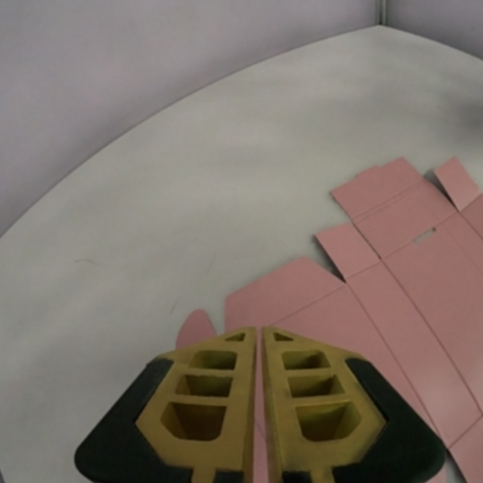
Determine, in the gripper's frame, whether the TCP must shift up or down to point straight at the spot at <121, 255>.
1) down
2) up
1) down
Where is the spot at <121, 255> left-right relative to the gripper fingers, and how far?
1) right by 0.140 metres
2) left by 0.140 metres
2) left by 0.140 metres
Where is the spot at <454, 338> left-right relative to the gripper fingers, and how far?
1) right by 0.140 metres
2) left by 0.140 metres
1) right by 0.140 metres
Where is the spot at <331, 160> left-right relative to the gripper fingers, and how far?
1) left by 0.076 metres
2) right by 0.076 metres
2) right by 0.076 metres
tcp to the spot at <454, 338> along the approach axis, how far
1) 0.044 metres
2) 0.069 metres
1) 0.044 metres
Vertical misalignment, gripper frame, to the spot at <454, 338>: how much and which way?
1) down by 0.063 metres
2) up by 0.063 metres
1) down by 0.063 metres
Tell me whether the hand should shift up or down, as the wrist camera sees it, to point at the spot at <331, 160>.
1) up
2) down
1) up
